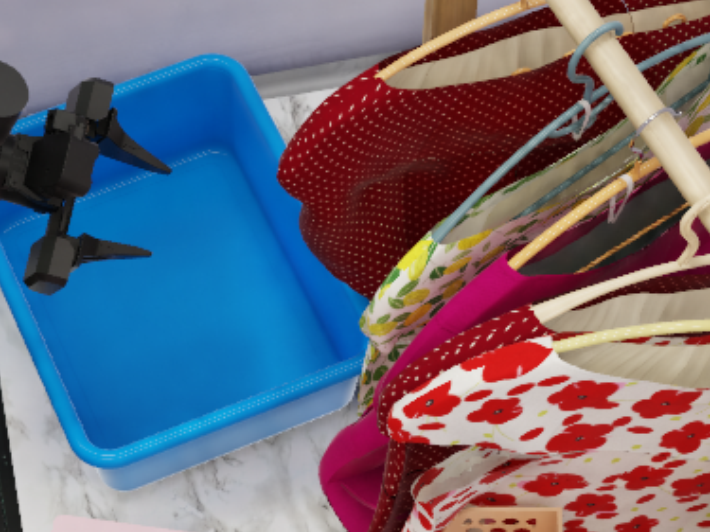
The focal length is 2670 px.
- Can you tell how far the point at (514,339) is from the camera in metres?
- Around 2.05 m
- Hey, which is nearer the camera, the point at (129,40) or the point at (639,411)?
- The point at (639,411)
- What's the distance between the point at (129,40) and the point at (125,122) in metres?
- Around 0.10 m
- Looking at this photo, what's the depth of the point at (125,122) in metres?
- Around 2.66 m
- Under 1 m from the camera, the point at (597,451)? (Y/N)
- N
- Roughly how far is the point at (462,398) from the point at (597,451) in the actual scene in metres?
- Around 0.18 m
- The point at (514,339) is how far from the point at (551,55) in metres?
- Around 0.37 m
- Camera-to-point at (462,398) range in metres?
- Around 2.02 m
